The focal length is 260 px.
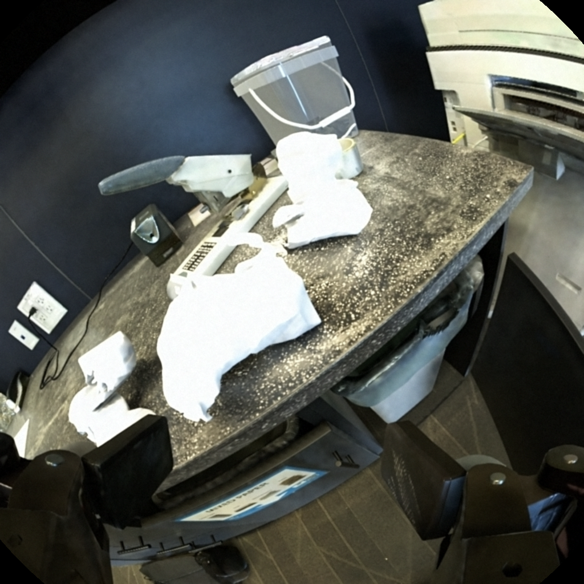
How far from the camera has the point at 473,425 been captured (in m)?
0.72

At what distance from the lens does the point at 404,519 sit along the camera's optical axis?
617mm

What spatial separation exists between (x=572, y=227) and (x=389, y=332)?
2.395 ft

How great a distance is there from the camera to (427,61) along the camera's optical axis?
69.6 cm

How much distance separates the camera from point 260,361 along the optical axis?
0.25 metres

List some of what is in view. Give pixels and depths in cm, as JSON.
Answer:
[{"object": "grey heavy-duty stapler", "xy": [258, 192], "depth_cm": 47.3}, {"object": "black power cord", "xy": [42, 384], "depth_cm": 47.8}, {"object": "electric pencil sharpener", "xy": [145, 229], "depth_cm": 47.1}, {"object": "mixed paper bin door", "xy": [255, 490], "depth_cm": 37.4}, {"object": "crumpled paper", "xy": [101, 425], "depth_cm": 21.7}]

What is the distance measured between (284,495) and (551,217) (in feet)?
3.34

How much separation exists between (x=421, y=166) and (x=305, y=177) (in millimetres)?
218

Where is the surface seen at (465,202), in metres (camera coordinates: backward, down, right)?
(-0.266, -0.111, 0.216)

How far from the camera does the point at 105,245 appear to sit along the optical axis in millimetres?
607

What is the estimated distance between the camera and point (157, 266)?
1.700 feet

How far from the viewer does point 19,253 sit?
1.512 ft

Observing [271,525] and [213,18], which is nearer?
[213,18]

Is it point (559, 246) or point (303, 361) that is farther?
point (559, 246)

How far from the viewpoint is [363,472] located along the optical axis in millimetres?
799

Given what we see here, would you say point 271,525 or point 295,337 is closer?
point 295,337

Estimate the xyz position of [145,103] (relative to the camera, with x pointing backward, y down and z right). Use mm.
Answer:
(-468, -470, -366)

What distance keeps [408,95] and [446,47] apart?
1.260ft
